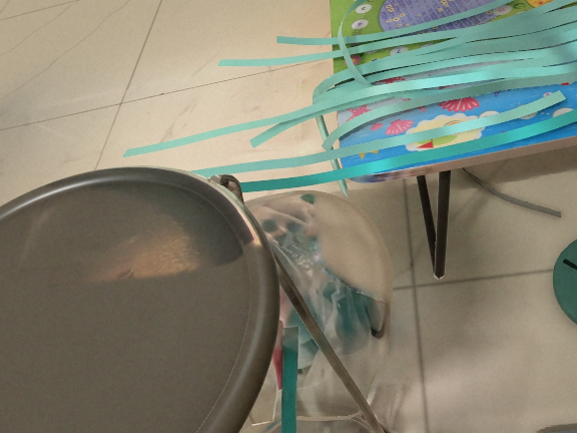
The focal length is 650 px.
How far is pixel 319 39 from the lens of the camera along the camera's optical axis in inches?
31.51

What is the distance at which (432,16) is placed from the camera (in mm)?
786

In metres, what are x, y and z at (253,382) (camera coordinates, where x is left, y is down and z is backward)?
(0.017, 0.080, -0.312)

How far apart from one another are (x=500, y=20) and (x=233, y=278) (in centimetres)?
52.6

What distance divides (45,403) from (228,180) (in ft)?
0.567

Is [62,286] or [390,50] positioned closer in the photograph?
[62,286]

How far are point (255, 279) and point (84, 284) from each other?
4.67 inches

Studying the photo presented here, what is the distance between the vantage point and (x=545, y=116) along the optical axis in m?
0.615

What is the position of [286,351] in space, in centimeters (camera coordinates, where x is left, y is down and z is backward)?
(0.2, 15.6, -75.1)

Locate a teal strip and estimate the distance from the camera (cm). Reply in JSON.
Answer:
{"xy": [344, 173], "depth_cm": 63.6}

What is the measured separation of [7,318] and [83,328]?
60 millimetres

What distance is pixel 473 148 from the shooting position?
2.000ft

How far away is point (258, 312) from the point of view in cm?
33.5

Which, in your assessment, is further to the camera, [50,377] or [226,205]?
[226,205]

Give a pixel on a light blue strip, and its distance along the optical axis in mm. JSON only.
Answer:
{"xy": [431, 133], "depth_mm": 640}

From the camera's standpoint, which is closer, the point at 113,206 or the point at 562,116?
the point at 113,206

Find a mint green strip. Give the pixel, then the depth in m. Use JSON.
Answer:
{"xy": [436, 22], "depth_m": 0.769}

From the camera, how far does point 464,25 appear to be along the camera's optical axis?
0.754m

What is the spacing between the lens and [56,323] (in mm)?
383

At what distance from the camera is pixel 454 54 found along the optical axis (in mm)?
712
